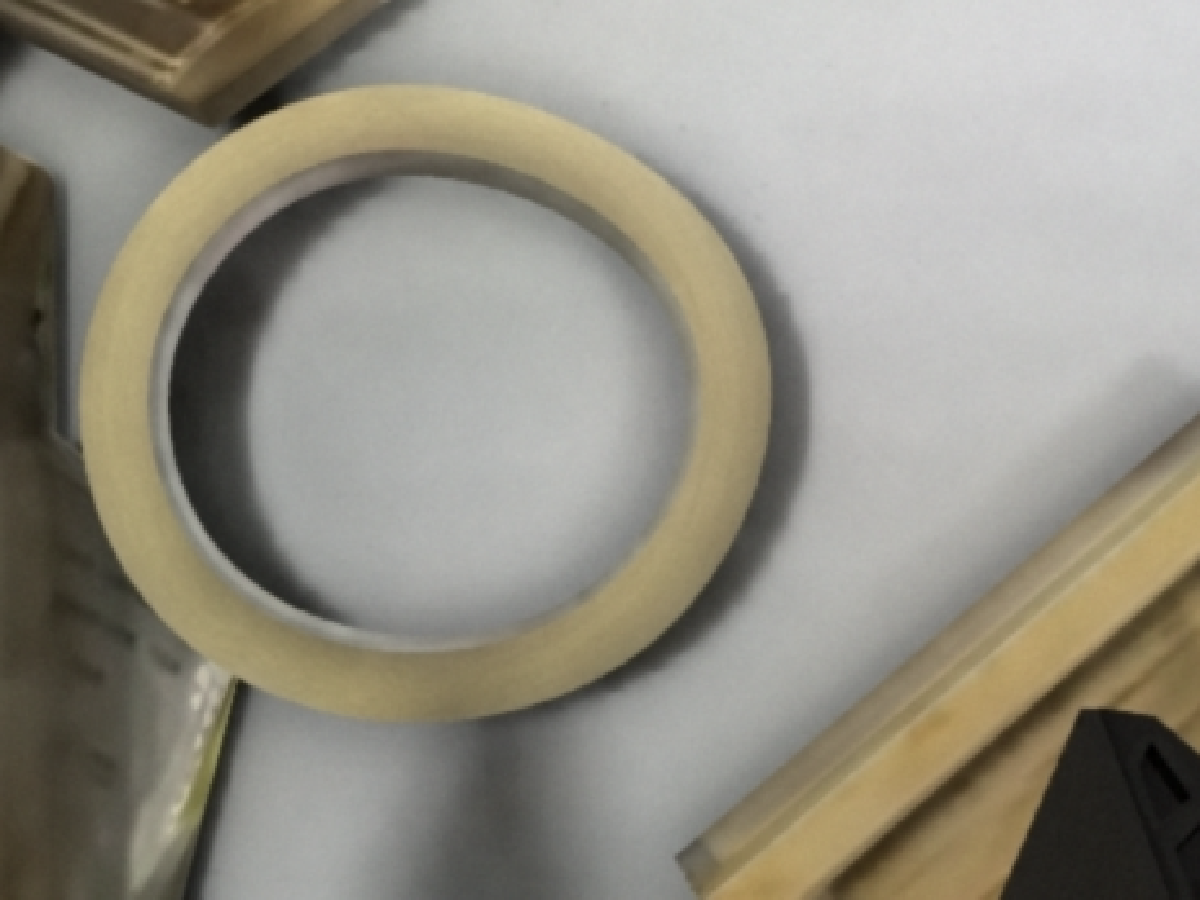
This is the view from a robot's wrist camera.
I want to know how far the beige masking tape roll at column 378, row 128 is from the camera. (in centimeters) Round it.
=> Roughly 26 cm.
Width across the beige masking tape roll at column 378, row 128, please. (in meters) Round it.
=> Something like 0.10 m.
